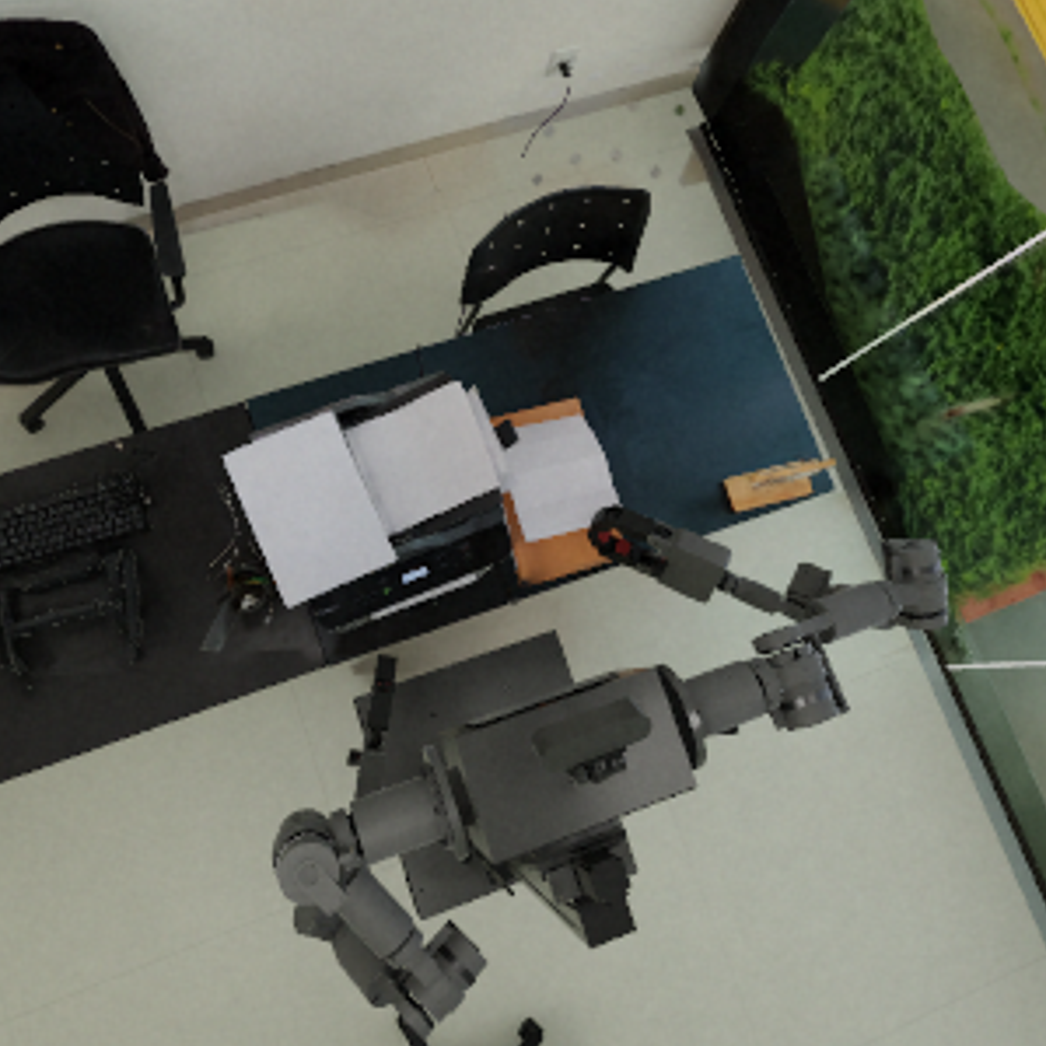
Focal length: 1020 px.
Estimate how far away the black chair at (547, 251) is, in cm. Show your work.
Actual span ≈ 46.9 cm
Opposite edges: (465, 276), (647, 223)
Span in pixels = √((647 − 465)² + (276 − 223)²) = 190 px
Distance = focal length × actual span ÷ span in pixels = 1020 × 46.9 ÷ 190 = 251.8 cm
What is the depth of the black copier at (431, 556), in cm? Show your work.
Actual span ≈ 39.8 cm
Opposite edges: (311, 610), (506, 523)
Span in pixels = √((506 − 311)² + (610 − 523)²) = 214 px
Distance = focal length × actual span ÷ span in pixels = 1020 × 39.8 ÷ 214 = 189.7 cm
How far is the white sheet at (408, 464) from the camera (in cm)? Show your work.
Actual span ≈ 23.3 cm
Opposite edges: (364, 483), (478, 434)
Span in pixels = √((478 − 364)² + (483 − 434)²) = 124 px
Distance = focal length × actual span ÷ span in pixels = 1020 × 23.3 ÷ 124 = 191.7 cm
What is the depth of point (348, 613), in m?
1.880
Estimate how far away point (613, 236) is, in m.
2.490
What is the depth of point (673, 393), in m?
2.330
